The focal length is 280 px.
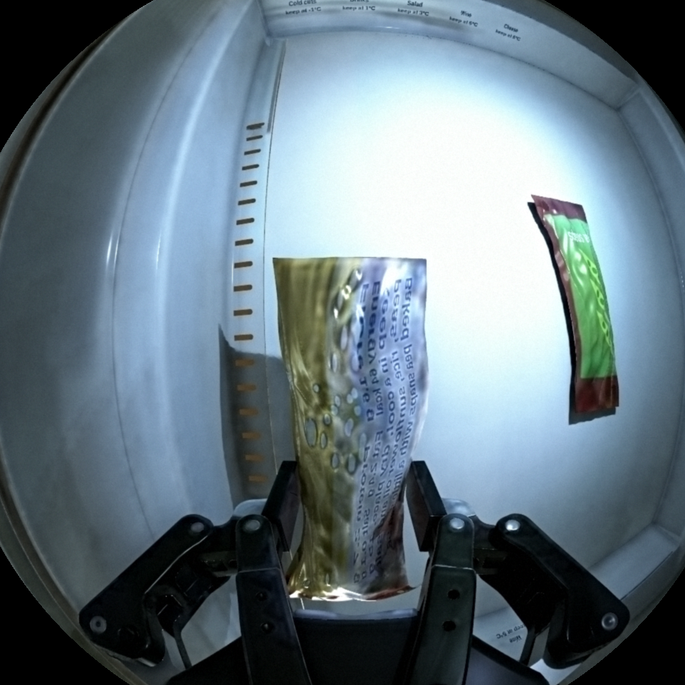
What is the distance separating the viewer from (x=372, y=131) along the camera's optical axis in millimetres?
163

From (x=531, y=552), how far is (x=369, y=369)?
8.3cm

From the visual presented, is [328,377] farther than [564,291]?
No

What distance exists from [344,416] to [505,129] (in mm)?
266

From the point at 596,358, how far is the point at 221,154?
0.293m

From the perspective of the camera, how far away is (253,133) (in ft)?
0.551

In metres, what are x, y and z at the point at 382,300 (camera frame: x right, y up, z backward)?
(0.015, 0.016, -0.103)

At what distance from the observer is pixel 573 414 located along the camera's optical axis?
157mm

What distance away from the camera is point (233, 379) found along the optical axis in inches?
6.31

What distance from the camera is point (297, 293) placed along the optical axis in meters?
0.107

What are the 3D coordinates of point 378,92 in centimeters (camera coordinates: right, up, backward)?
(2.8, 21.0, -16.4)

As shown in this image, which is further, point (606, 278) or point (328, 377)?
point (606, 278)

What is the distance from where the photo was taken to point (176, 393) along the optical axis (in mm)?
105

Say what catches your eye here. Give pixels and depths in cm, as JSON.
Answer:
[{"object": "shiny snack package", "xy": [342, 471], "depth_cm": 9.4}]

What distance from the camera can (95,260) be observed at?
71 mm

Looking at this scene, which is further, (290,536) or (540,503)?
(540,503)

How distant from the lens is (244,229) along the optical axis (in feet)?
0.536

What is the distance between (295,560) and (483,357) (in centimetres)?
15.6
